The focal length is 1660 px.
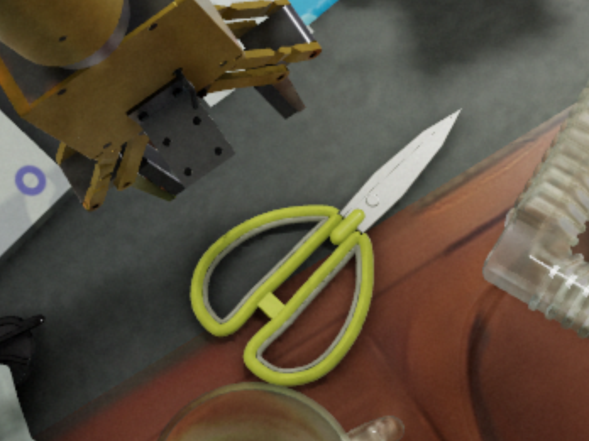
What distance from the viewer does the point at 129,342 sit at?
0.931m

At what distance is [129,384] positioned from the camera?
925mm

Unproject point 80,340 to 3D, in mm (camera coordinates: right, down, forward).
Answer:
(-121, 68, 932)

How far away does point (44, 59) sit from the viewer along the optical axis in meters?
0.611

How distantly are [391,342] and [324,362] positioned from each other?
41 millimetres

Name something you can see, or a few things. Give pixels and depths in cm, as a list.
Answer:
- yellow-green handled scissors (376, 191): 94.5 cm

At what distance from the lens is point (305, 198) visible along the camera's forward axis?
3.123 feet

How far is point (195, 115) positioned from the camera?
0.716 m

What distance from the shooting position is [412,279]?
0.939 meters

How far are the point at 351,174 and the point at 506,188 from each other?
0.087m

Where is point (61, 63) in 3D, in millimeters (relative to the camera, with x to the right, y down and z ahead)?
(-87, -59, 616)

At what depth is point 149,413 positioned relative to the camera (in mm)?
921

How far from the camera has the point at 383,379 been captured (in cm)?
92.5
